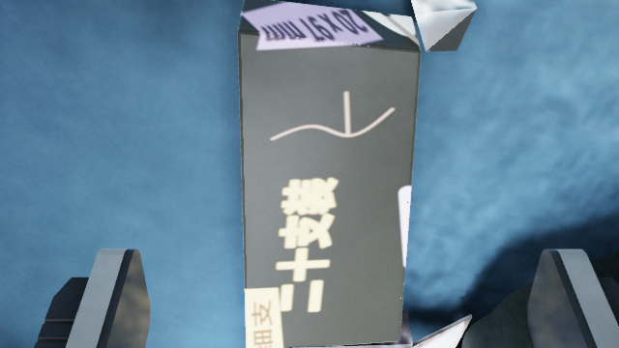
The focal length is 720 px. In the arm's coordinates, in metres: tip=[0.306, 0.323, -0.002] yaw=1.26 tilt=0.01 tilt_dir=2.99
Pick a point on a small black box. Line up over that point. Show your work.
Small black box: at (291, 68)
Going straight down, the gripper lands at: (333, 145)
Error right in the picture ≈ -0.010 m
Error up in the picture ≈ 0.022 m
Picture right, in the arm's axes = (cos(yaw), sin(yaw)) = (cos(1.26), sin(1.26)) = (0.306, 0.952)
Picture up, in the arm's axes = (-sin(yaw), cos(yaw)) = (-0.952, 0.306)
Move = error right × picture right + error up × picture up = -0.010 × (0.306, 0.952) + 0.022 × (-0.952, 0.306) = (-0.024, -0.003) m
Target = tip + move = (0.306, 0.323) + (-0.024, -0.003) = (0.282, 0.320) m
Length of the move = √((-0.024)² + (-0.003)²) = 0.024 m
Lined up already (within 0.02 m)? 0.024 ≥ 0.02, so no
